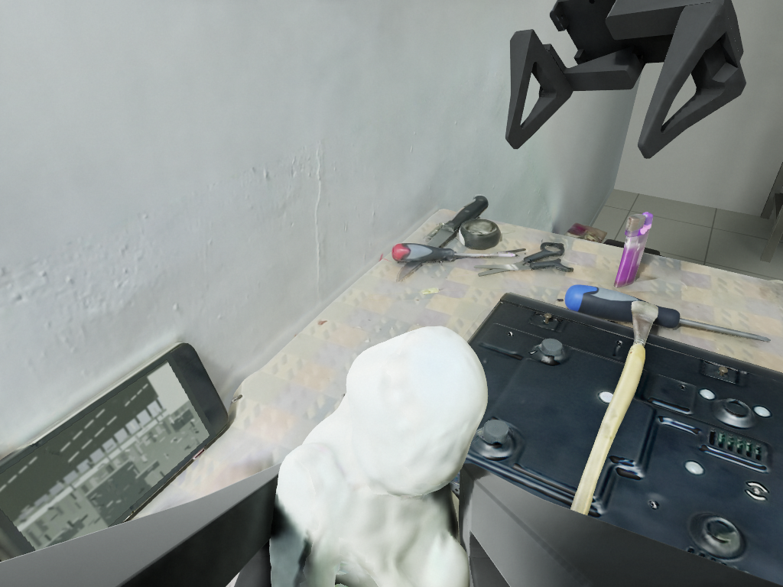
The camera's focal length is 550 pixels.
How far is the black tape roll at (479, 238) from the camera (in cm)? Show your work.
Actual size ≈ 4.6 cm
Edge pixels: (458, 234), (500, 234)
Size in the image = 500 - 458 = 42 px
Distance = focal length × actual size / size in the image = 550 × 4.6 / 42 = 60.2 cm
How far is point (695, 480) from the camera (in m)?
0.307
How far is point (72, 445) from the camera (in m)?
0.300
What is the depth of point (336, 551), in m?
0.089
